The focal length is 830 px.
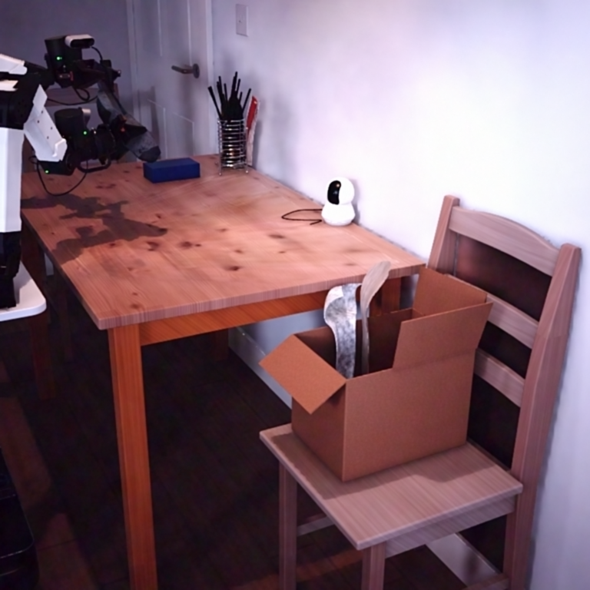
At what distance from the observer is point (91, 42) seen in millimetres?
1968

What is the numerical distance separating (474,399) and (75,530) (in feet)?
3.543

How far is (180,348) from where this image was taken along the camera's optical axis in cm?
311.7

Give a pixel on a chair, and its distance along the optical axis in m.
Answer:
[462,500], 1.562 m

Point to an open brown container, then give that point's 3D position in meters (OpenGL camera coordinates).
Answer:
[366,419], at (0.136, -0.235, -1.577)

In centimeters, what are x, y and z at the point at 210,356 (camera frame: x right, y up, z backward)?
(-31.2, -22.5, -306.1)

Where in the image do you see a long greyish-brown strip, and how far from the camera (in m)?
(367, 292), 1.729 m

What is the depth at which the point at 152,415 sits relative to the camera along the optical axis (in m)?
2.676

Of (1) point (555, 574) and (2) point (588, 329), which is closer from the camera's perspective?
(2) point (588, 329)

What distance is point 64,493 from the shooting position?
2293mm

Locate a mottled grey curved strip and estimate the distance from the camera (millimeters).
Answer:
[346, 310], 1780 millimeters

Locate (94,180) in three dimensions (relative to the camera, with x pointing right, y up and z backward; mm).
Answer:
(-601, 341, -2489)

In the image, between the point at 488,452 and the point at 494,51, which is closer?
the point at 494,51

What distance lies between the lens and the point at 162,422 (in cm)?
263.8

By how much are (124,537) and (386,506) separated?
2.852ft

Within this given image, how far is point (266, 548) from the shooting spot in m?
2.092

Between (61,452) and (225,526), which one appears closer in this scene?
(225,526)

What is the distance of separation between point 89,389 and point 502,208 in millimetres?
1687

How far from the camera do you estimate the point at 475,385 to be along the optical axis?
182.2 centimetres

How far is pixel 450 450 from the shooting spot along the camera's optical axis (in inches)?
67.54

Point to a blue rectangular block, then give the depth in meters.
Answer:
(178,167), 2.485 meters

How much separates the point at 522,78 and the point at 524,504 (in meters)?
0.825
